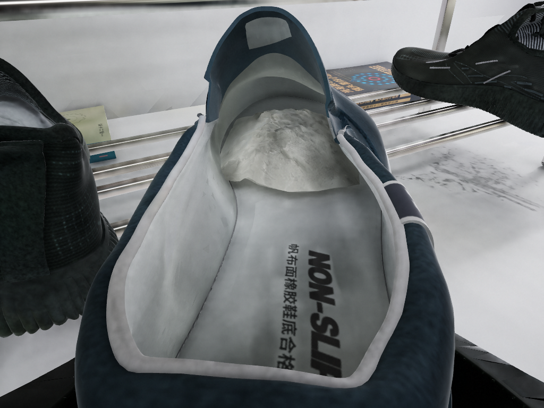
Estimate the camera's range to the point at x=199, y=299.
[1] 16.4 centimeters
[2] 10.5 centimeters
2
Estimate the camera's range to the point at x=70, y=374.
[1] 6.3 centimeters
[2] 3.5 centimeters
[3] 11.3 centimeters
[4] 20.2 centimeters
1
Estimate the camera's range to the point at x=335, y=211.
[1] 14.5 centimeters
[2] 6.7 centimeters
1
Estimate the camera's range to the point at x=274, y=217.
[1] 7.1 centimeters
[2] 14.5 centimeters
2
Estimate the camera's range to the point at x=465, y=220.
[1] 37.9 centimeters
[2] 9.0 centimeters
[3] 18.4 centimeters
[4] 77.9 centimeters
1
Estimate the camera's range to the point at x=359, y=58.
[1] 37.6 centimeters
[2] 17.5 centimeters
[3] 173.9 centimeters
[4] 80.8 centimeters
4
